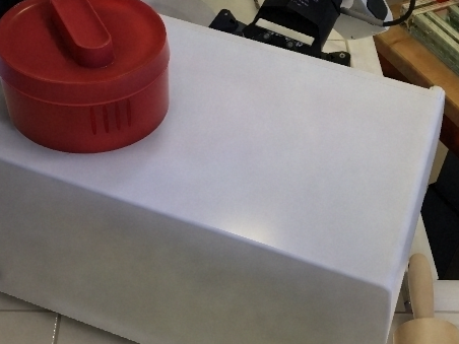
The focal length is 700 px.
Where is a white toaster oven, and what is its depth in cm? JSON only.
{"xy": [277, 200], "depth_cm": 47.6}
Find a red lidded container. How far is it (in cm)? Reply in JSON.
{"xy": [111, 53], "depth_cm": 46.7}
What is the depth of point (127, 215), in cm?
47.6
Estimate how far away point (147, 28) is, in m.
0.50
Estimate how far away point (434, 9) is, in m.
1.20
